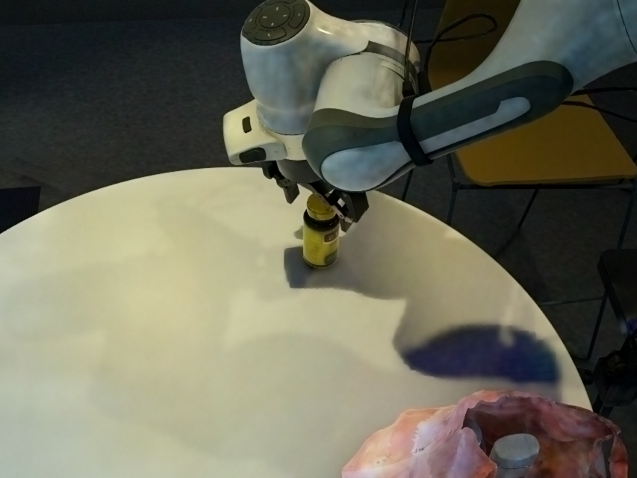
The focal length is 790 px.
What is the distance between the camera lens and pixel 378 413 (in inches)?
37.42

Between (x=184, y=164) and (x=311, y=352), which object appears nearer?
(x=311, y=352)

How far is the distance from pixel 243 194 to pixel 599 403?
2.100 ft

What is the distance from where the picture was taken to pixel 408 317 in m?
1.050

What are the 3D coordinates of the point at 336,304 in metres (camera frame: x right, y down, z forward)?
(0.024, 0.088, 1.064)

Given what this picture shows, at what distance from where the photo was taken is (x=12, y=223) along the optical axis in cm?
263.3

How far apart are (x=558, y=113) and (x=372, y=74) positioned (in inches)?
53.28

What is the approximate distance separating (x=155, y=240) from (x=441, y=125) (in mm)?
569

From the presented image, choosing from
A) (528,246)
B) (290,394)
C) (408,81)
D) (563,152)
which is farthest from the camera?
(528,246)

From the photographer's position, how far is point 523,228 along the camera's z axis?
271.3cm

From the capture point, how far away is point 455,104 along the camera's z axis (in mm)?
680

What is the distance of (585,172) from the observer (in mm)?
1809

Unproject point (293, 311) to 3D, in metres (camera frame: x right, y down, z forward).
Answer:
(-0.033, 0.097, 1.055)

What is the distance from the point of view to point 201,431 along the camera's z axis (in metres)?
0.931

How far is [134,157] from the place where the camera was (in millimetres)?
2896

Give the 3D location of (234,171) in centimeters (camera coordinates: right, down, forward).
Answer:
(-13.1, -10.6, 124.4)

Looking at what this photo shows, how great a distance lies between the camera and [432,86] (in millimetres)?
1976

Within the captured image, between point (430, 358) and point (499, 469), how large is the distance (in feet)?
0.744

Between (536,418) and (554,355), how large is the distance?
0.212 metres

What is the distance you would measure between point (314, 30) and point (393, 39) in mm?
83

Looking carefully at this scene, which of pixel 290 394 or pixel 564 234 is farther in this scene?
pixel 564 234

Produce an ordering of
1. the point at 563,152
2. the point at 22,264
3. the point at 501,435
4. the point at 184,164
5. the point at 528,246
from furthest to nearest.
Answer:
the point at 184,164
the point at 528,246
the point at 563,152
the point at 22,264
the point at 501,435

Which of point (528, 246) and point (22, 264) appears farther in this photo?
point (528, 246)
